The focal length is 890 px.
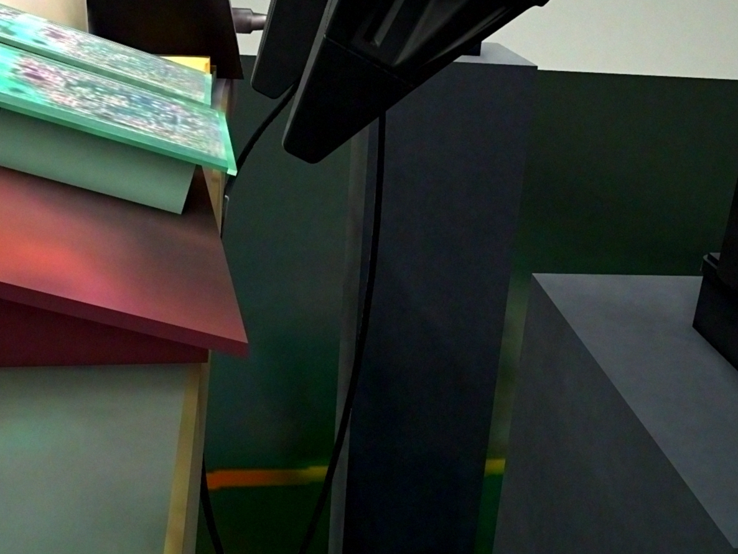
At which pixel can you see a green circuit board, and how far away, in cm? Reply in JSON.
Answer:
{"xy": [160, 160], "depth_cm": 26.0}

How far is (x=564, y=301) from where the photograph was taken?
27.7cm

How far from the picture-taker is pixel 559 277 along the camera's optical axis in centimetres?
29.6

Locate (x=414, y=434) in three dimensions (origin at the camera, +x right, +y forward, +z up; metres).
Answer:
(0.044, 0.874, -0.155)

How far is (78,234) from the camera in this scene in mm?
227

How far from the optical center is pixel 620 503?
22.3 cm

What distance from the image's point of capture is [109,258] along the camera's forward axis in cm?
22.0

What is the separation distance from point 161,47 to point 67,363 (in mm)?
394

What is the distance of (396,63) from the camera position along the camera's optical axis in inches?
9.07

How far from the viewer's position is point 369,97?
0.772 feet

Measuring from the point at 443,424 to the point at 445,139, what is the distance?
28.6cm

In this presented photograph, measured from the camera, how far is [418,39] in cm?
22.8

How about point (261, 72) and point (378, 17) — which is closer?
point (378, 17)

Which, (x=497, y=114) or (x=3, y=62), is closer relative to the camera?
(x=3, y=62)

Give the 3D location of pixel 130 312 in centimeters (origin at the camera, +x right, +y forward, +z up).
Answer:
(-5.3, 19.8, -0.8)

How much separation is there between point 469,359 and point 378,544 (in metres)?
0.23

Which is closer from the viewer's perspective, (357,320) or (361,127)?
(361,127)

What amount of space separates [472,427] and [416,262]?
0.617ft
